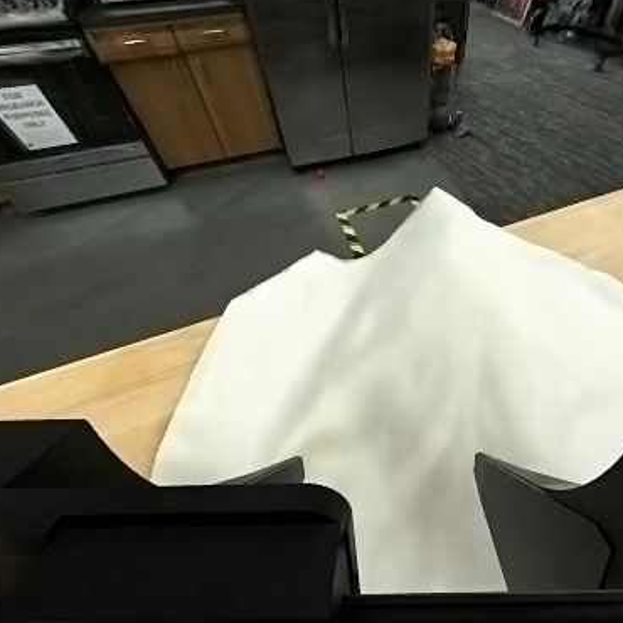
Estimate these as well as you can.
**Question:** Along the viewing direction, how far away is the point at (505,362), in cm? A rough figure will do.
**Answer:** 17 centimetres.

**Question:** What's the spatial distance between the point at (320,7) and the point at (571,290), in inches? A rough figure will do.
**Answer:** 76 inches.

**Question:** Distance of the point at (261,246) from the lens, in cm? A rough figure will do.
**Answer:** 187 centimetres.

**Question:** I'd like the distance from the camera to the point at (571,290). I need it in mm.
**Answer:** 172 millimetres.

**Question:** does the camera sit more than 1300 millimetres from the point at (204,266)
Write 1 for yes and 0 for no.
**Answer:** 1

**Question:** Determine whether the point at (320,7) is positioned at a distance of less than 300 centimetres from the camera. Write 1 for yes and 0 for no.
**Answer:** 1

